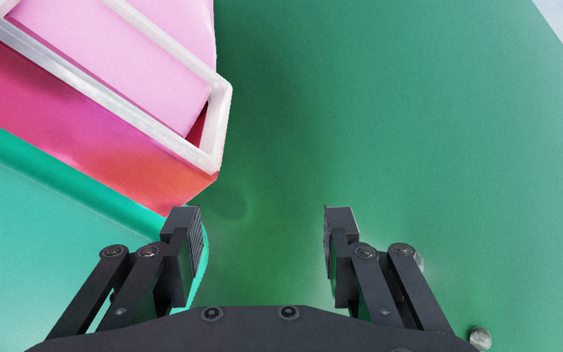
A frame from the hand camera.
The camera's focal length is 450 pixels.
Query: From where this photo was taken, how far away is the surface at (127,23) in centimeters? Roughly is fine. Return JSON.
Result: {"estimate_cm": 23}
Query: From where this photo was taken, how far away is the red box at (94,133) in centimeters? Roughly is fine. Return JSON.
Result: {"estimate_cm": 19}
Query: From where this photo was taken, how far away is the surface at (112,119) in centimeters? Roughly is fine. Return JSON.
Result: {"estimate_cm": 19}
Query: From where this photo was taken, how far away is the surface at (400,160) in centimeters? Roughly is fine. Return JSON.
Result: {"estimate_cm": 43}
Query: From where this photo was taken, how far away is the surface at (288,264) in centimeters? Roughly is fine. Return JSON.
Result: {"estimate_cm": 33}
Query: From where this photo was taken, how far away is the surface at (119,259) in centimeters? Roughly is fine. Return JSON.
Result: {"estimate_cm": 12}
